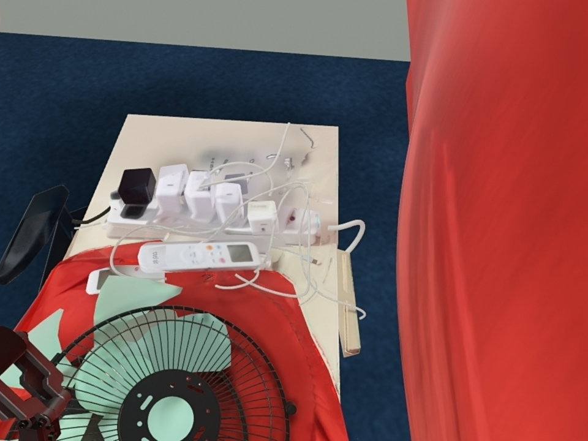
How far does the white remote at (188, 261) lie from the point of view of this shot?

64 cm

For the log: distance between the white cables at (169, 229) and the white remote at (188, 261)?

5 cm

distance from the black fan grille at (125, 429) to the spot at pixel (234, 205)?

30 cm

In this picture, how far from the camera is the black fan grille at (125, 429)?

47 cm

